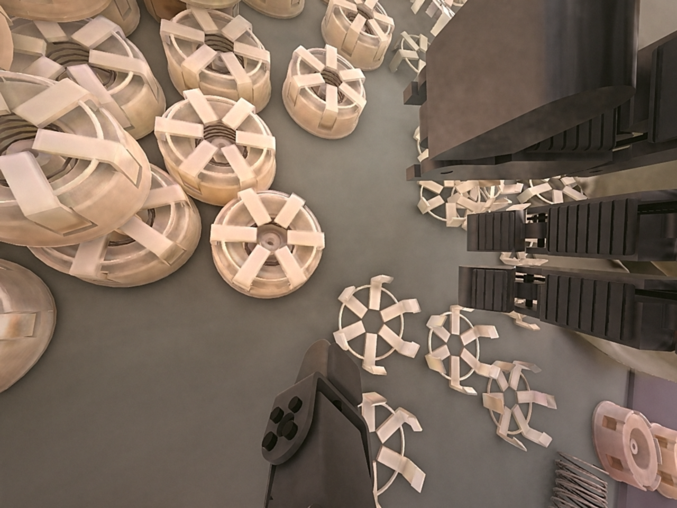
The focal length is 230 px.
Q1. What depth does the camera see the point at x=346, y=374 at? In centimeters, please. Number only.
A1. 8.7

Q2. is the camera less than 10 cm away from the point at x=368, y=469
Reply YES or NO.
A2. YES

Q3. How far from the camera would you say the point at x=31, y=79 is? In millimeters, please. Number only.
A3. 82

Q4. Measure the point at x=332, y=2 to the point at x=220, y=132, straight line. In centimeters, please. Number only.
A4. 15.1

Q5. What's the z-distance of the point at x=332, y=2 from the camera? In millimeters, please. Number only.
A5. 185

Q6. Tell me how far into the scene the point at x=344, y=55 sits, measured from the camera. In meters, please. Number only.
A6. 0.203

